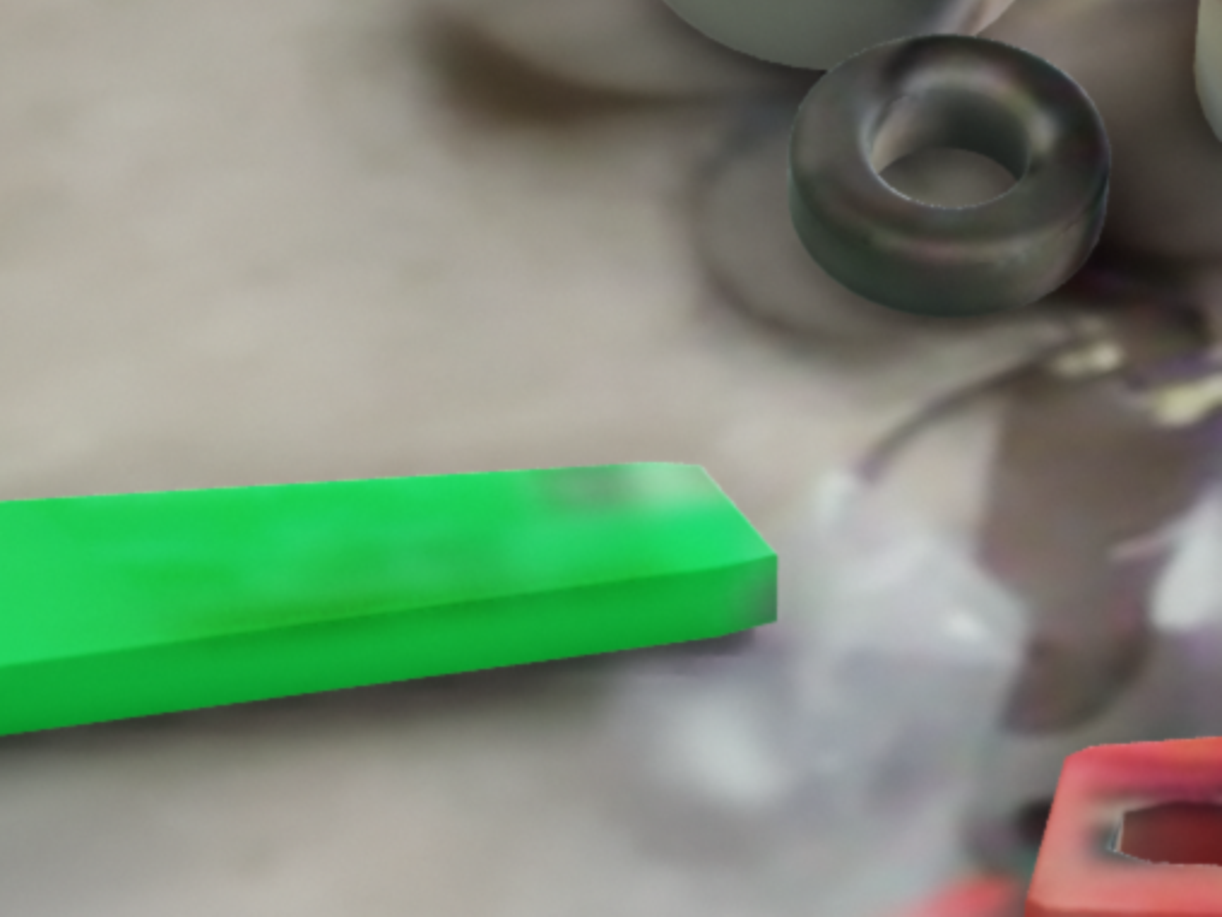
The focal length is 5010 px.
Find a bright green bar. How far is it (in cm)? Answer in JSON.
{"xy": [463, 561], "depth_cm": 48.6}
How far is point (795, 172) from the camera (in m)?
0.522
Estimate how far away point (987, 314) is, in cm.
51.9
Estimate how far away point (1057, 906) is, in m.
0.450
